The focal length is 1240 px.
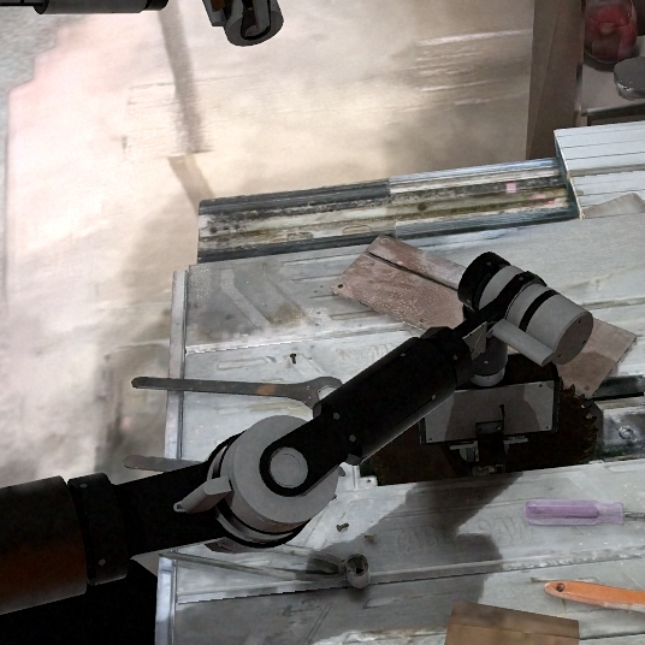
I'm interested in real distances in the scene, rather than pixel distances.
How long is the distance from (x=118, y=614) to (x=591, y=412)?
2.607 ft

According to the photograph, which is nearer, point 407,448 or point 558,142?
point 407,448

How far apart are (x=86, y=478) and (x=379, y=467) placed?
23.01 inches

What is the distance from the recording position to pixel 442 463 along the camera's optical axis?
1.410 metres

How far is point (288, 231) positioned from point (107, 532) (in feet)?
2.968

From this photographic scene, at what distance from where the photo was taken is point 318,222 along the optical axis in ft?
5.626

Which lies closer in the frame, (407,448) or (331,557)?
(331,557)

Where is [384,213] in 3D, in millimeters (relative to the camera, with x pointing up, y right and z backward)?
(150, 85, -1713)

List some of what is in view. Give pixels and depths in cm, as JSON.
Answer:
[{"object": "open end wrench", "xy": [312, 396], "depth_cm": 141.1}, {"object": "purple handled screwdriver", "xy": [543, 510], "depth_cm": 123.4}]

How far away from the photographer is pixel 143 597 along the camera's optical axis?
180.5 cm

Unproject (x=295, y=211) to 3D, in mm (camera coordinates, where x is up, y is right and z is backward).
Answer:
(155, -38, -1733)

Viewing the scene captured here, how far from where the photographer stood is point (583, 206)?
1619 millimetres

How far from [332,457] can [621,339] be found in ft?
2.120

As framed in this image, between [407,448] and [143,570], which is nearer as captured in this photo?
[407,448]

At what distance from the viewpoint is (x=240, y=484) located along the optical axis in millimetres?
849

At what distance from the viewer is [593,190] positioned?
1641 mm

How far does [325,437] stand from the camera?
0.878 meters

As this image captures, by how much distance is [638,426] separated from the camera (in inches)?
54.35
